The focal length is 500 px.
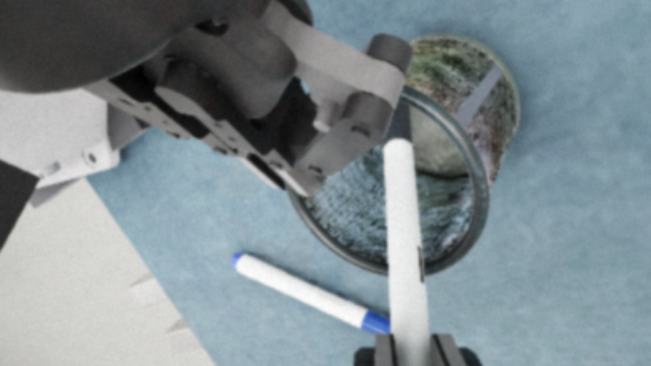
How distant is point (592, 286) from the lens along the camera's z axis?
278mm

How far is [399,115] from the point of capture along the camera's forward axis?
23.5 centimetres

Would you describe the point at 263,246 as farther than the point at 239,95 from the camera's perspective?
Yes

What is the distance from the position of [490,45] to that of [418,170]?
81mm

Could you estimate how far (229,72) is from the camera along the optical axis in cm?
12.0

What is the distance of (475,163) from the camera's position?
0.561ft

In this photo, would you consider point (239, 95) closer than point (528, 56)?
Yes

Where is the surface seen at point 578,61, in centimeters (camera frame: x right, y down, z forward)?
(12.2, -5.8, 23.2)

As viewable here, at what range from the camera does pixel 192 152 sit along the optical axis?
0.387 meters

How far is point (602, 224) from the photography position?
26.0 centimetres

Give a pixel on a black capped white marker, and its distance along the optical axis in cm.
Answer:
(415,322), 17.2 cm

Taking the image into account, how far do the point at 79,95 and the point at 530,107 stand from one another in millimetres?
299

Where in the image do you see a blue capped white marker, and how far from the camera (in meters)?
(256, 269), 0.392 meters

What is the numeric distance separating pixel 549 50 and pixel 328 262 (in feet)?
0.695

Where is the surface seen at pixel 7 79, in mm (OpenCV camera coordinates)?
(-57, -18, 94)

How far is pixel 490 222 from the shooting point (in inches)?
11.49

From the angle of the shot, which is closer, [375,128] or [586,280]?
[375,128]

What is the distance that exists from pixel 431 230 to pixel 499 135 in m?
0.056

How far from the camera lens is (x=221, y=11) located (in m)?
0.098
